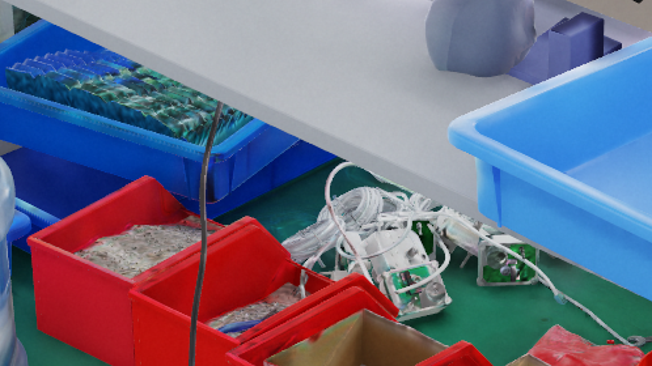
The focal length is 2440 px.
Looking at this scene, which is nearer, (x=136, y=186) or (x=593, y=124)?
(x=593, y=124)

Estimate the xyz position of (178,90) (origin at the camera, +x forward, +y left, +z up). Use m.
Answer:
(2.851, 0.171, 0.107)

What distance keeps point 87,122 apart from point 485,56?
787 mm

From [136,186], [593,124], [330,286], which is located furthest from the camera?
[136,186]

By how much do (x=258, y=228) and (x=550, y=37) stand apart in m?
0.63

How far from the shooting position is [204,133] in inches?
108.45

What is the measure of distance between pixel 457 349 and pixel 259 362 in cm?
19.6

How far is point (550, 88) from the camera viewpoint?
190.2cm

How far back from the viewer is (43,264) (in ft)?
8.50

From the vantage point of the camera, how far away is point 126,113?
276.2cm

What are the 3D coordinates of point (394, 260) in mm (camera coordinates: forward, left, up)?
(2676, -75, -85)

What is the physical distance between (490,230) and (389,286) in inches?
8.42

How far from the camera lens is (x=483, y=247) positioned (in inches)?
106.18

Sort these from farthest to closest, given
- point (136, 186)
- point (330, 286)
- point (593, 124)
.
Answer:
point (136, 186) → point (330, 286) → point (593, 124)

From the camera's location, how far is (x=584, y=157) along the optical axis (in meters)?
1.95

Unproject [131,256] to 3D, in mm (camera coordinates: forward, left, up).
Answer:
(2631, 209, -80)

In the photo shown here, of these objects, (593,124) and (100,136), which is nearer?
(593,124)

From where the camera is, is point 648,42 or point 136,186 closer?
point 648,42

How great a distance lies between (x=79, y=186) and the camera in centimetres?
292.7

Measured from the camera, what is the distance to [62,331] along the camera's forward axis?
2.61m

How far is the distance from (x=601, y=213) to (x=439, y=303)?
0.92 metres

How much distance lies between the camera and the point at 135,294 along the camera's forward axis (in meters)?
2.48

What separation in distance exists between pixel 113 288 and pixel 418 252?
0.37m
